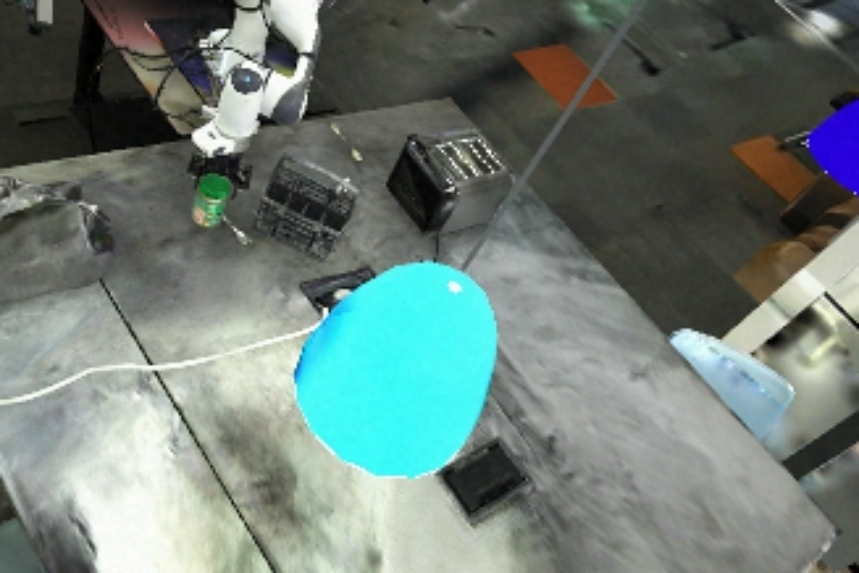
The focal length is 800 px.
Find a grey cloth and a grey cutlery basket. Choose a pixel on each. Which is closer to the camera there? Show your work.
Grey cloth: pixel (51, 258), depth: about 168.7 cm
Grey cutlery basket: pixel (285, 203), depth: about 199.7 cm
Compare the depths: 168.7 < 199.7
Answer: grey cloth
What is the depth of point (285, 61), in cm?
268.6
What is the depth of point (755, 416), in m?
2.647
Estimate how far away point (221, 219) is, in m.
2.043
